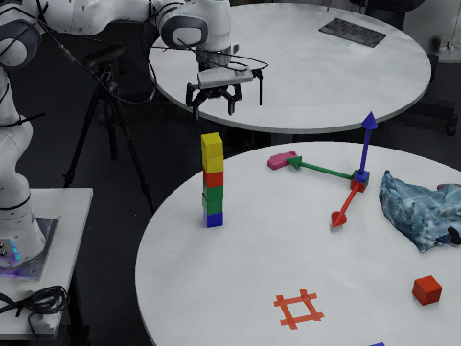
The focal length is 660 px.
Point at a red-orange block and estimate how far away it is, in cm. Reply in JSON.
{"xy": [427, 289], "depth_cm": 168.0}
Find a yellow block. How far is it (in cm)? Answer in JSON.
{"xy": [209, 164], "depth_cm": 183.9}
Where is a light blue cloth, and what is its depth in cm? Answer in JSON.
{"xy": [451, 205], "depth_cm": 194.0}
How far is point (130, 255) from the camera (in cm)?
294.1
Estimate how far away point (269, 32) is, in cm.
310.3
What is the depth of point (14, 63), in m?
1.48
